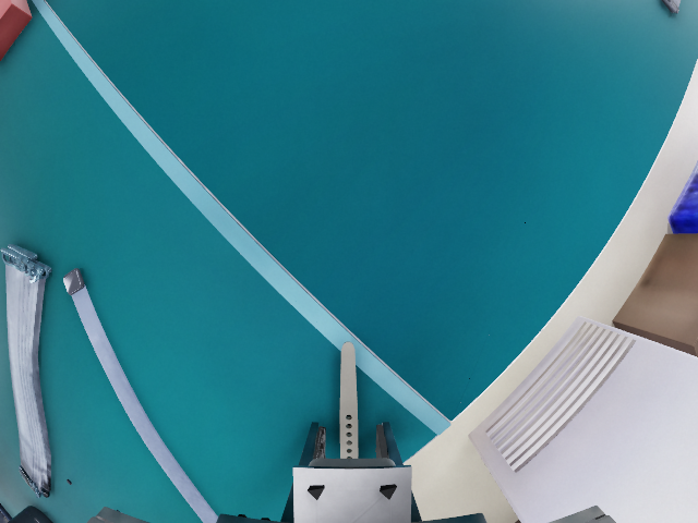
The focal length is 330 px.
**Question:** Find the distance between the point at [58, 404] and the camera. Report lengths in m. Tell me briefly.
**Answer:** Depth: 0.172 metres.

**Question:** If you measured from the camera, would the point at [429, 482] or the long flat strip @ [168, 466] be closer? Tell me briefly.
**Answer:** The closer one is the long flat strip @ [168, 466].

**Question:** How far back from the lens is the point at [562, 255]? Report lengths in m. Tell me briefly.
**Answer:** Close to 0.164 metres.

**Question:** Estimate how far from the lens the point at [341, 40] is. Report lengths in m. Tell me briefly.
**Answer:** Around 0.157 metres.

